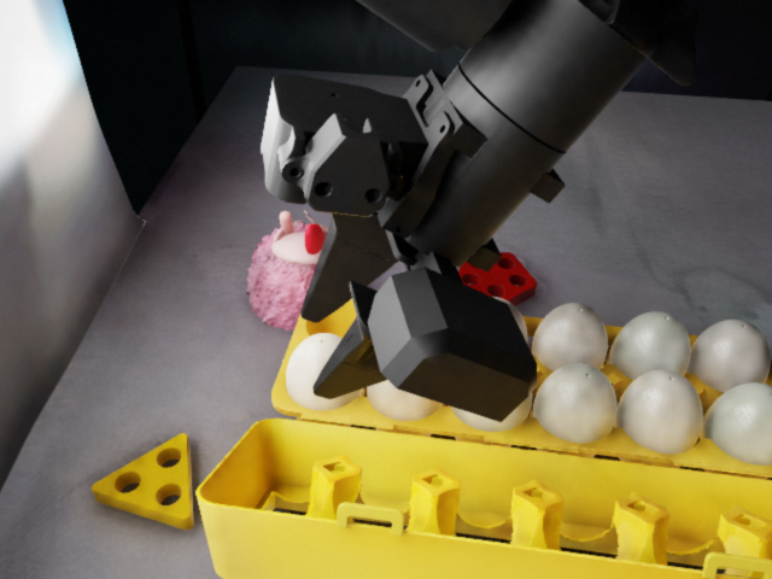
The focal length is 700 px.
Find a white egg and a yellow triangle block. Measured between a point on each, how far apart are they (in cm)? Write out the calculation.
White egg: pixel (577, 386), depth ≈ 33.8 cm
Yellow triangle block: pixel (173, 477), depth ≈ 34.5 cm
Difference in the image plane ≈ 20.1 cm
Depth difference = 34.5 - 33.8 = 0.7 cm
Total distance = √(difference in the image plane² + depth difference²) = √(20.1² + 0.7²) = 20.1 cm
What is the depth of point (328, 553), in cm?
26.3
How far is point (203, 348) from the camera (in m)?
0.428
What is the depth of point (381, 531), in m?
0.257
